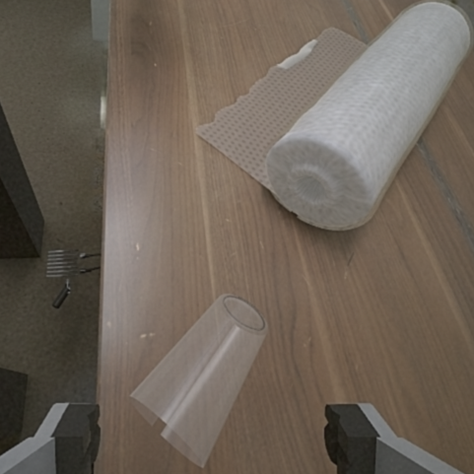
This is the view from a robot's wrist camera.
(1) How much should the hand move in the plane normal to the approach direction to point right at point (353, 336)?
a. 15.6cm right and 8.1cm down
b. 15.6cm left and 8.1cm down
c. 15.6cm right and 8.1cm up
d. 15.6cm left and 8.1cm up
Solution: a.
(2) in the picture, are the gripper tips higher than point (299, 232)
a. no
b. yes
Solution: a.
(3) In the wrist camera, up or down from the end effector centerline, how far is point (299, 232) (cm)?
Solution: 1.7cm up
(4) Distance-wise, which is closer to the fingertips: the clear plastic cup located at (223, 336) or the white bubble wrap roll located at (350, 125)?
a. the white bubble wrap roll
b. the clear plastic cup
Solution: b.
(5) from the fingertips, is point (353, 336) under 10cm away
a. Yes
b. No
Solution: b.
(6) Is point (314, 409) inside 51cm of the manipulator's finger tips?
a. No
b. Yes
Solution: b.
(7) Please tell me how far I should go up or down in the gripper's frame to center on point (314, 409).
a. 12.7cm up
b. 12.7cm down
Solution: b.
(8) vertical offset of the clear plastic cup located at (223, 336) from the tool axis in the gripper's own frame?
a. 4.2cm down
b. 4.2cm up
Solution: a.
